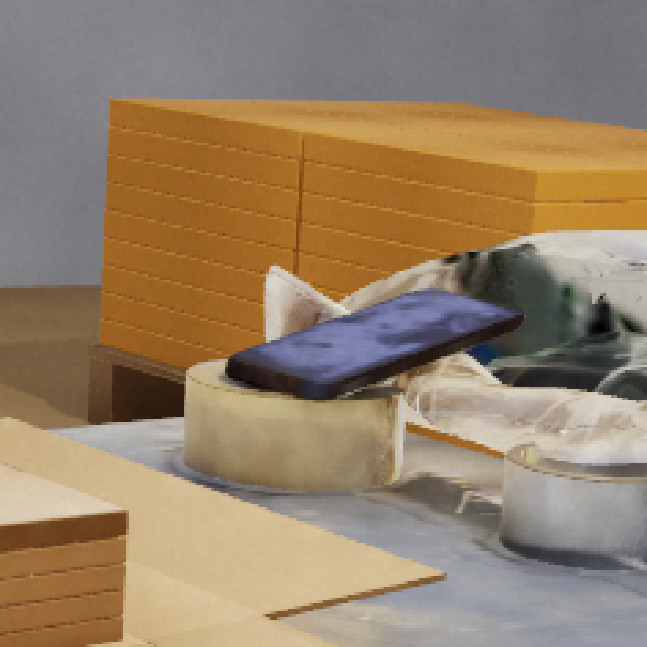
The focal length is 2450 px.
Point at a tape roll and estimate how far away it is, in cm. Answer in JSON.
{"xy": [291, 450], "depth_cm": 123.4}
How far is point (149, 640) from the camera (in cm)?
84.6
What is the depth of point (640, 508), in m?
1.12
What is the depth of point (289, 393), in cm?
123.2
